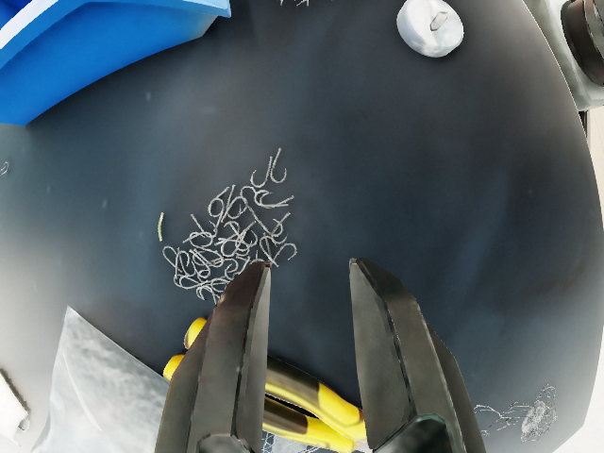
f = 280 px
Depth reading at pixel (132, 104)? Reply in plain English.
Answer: About 5 in.
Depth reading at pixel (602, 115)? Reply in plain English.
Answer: About 32 in.
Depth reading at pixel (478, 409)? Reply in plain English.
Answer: About 7 in.
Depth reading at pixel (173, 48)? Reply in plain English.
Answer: About 5 in.
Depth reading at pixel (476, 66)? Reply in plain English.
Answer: About 5 in.
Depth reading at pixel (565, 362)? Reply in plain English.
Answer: About 7 in.
